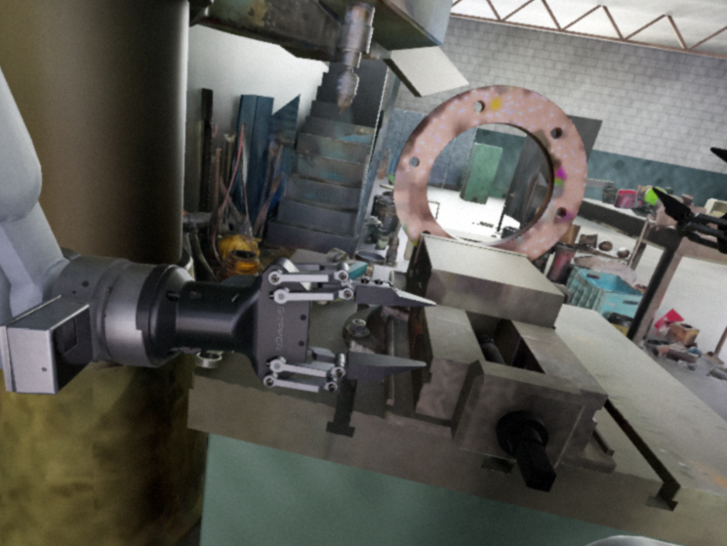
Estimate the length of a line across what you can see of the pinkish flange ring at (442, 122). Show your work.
Physical span ≈ 26.2 cm
Opposite edges: (399, 157), (586, 181)
Apparent span = √((586 - 399)² + (181 - 157)²) = 189 px
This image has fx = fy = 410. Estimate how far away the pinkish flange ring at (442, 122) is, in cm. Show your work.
Depth = focal length × physical span / apparent span = 410 × 26.2 / 189 = 56.8 cm
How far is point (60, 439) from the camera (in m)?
0.670
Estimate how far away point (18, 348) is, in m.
0.211
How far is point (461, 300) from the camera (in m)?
0.471
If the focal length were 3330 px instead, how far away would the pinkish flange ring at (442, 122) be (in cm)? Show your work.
Depth = focal length × physical span / apparent span = 3330 × 26.2 / 189 = 461.6 cm
